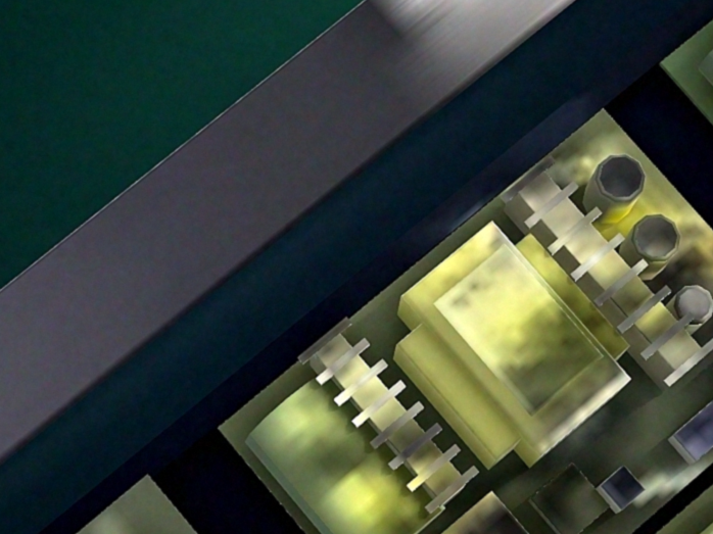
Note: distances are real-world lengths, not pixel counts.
distance from the point at <124, 481> to the point at <449, 407> - 2.7 inches
depth reading for the point at <643, 424> - 16.5 inches
the point at <509, 280> z-depth - 15.7 inches
estimated 3D distance, the point at <596, 287> to the point at <534, 322> - 0.7 inches
the point at <449, 407> camera range - 15.8 inches
the point at <509, 280> distance from the point at <223, 533> - 3.1 inches
